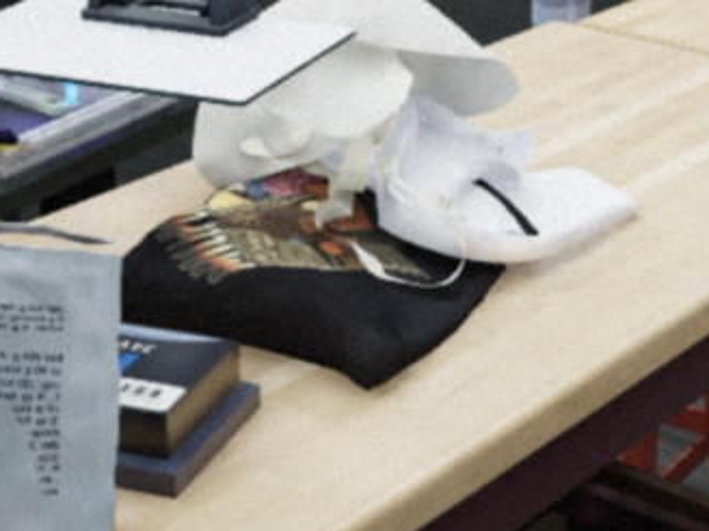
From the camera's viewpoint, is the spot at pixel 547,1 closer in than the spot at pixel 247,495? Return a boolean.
False
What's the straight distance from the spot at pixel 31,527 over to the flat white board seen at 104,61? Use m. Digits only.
0.46
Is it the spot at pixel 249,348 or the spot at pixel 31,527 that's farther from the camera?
spot at pixel 249,348
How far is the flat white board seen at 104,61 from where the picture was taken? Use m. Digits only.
1.53
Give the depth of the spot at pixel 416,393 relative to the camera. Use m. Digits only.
1.55
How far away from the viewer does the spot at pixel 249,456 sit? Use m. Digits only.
1.46
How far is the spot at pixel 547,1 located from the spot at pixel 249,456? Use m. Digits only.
1.51
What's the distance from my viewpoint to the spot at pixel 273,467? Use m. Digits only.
1.45
